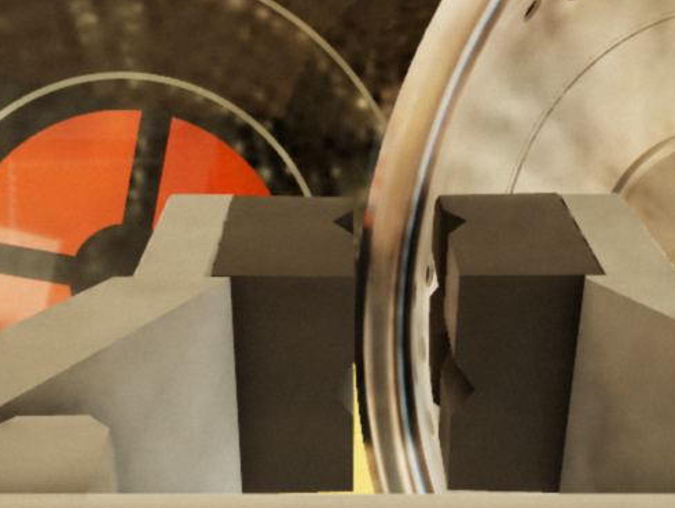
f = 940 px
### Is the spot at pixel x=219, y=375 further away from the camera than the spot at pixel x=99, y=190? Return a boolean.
false

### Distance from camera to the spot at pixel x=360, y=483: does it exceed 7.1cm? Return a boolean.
true

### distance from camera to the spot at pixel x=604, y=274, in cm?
6.1cm

